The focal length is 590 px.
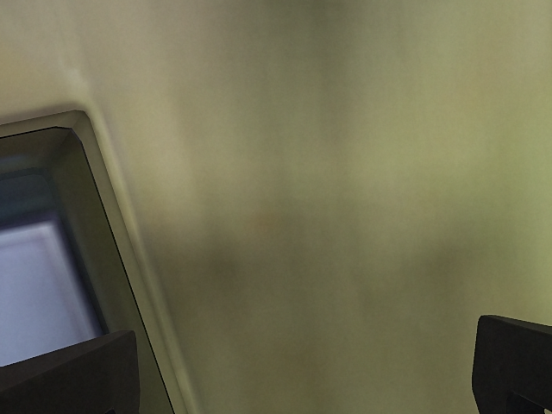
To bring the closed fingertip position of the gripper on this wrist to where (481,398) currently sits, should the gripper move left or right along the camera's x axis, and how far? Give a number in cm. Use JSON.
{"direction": "right", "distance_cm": 2.9}

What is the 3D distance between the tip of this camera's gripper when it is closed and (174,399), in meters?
0.075

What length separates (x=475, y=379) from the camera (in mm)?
101

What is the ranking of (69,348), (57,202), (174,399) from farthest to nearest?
(174,399) → (57,202) → (69,348)

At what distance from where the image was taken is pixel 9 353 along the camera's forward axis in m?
0.130

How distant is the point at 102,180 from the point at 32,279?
0.103 ft

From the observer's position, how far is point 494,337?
92 millimetres

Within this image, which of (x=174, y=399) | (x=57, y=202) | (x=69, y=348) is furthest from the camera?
(x=174, y=399)

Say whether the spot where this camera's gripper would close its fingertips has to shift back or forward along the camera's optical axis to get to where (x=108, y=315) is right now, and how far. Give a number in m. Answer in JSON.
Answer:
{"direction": "forward", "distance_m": 0.029}

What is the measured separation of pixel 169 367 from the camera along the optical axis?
16.9 cm

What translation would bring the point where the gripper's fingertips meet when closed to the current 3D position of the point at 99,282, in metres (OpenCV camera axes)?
(-0.044, -0.009, 0.028)

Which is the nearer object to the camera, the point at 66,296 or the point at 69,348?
the point at 69,348

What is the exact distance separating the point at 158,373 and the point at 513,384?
9.5 cm

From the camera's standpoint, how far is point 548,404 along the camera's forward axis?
75mm

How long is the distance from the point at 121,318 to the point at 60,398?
0.230 ft

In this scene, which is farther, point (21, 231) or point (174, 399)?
point (174, 399)

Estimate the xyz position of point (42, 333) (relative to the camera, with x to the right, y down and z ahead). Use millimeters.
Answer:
(-51, 28, 129)

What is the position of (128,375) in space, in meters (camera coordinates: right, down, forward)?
(-0.024, 0.027, 0.095)

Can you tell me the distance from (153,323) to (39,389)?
0.101 metres

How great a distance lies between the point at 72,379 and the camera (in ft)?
0.234

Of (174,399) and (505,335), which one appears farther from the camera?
(174,399)

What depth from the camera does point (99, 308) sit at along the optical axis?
0.420 feet

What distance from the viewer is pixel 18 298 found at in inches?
4.96

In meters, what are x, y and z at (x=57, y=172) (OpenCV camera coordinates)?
(-0.045, -0.007, 0.121)

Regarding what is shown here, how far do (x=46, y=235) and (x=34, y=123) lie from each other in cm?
3.5

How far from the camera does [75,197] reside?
126 mm
